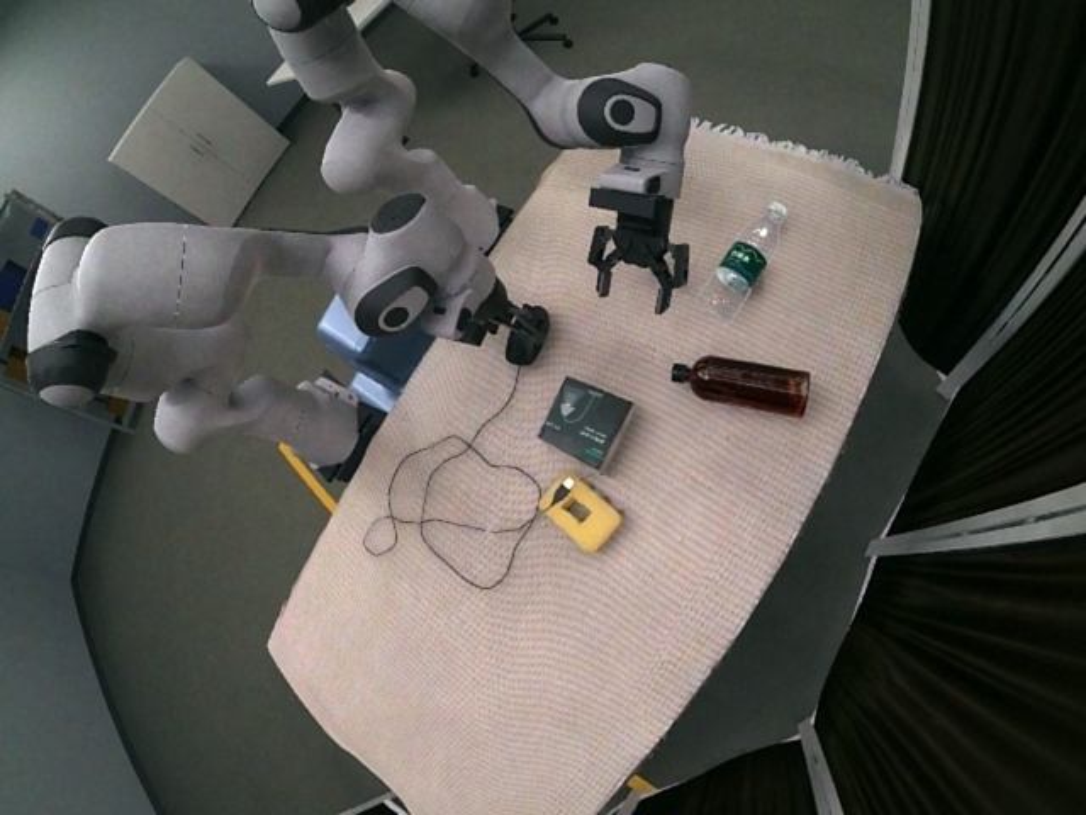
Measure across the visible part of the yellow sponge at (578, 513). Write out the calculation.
True size ≈ 7.2 cm
Opposite edges: (563, 531), (597, 493)
Size in pixels = sqrt((597 - 563)^2 + (531 - 493)^2) = 51 px
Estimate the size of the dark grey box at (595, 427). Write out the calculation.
True size ≈ 11.0 cm
Opposite edges: (551, 405), (620, 440)
Size in pixels = sqrt((620 - 551)^2 + (440 - 405)^2) = 77 px
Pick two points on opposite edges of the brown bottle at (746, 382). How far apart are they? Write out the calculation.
True size ≈ 6.2 cm
Opposite edges: (742, 407), (750, 361)
Size in pixels = sqrt((750 - 742)^2 + (407 - 361)^2) = 47 px
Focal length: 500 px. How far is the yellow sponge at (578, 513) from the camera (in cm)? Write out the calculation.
Distance from the camera = focal length * true size / size in pixels = 500 * 7.2 / 51 = 70.6 cm
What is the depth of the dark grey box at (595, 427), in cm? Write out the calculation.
Distance from the camera = focal length * true size / size in pixels = 500 * 11.0 / 77 = 71.4 cm
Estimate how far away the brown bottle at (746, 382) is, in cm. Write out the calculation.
Distance from the camera = focal length * true size / size in pixels = 500 * 6.2 / 47 = 66.0 cm
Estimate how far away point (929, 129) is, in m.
0.642
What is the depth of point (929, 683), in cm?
44.5
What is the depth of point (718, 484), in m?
0.652
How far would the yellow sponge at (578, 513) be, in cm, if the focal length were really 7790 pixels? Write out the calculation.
Distance from the camera = focal length * true size / size in pixels = 7790 * 7.2 / 51 = 1099.8 cm
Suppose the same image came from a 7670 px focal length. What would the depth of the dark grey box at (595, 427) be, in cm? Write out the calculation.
Distance from the camera = focal length * true size / size in pixels = 7670 * 11.0 / 77 = 1095.7 cm
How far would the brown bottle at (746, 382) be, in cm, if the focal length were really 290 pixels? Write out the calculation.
Distance from the camera = focal length * true size / size in pixels = 290 * 6.2 / 47 = 38.3 cm
